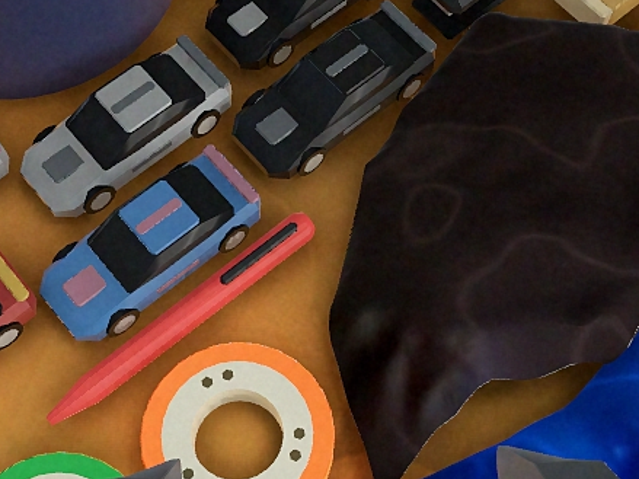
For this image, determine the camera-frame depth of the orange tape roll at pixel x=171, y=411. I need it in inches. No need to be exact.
12 in

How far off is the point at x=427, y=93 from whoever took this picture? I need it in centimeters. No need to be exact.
34 cm

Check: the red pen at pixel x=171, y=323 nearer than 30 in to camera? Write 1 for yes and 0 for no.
1

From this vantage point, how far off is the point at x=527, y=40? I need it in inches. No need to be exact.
14 in

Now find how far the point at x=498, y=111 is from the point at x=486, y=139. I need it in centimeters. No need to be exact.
1 cm

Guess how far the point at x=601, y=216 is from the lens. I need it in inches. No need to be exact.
12 in

